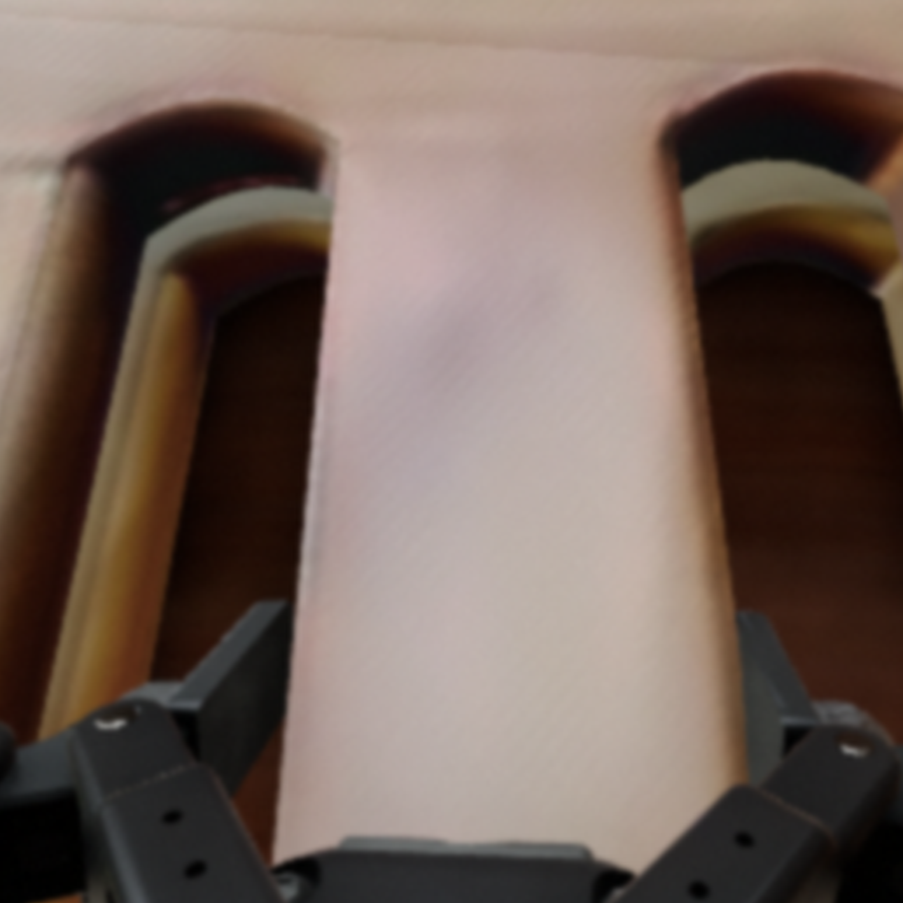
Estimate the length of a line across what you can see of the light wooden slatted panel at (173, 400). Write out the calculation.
Real size ≈ 14.3 cm
Opposite edges: (49, 684), (268, 185)
Size in pixels = √((268 − 49)² + (684 − 185)²) = 545 px
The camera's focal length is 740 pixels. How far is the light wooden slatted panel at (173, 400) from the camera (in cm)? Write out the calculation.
Depth = focal length × real size ÷ size in pixels = 740 × 14.3 ÷ 545 = 19.4 cm
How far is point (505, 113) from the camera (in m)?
0.186
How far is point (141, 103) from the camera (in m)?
0.191
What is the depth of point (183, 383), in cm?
22.4
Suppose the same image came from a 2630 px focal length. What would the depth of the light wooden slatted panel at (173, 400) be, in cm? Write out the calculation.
Depth = focal length × real size ÷ size in pixels = 2630 × 14.3 ÷ 545 = 69.0 cm
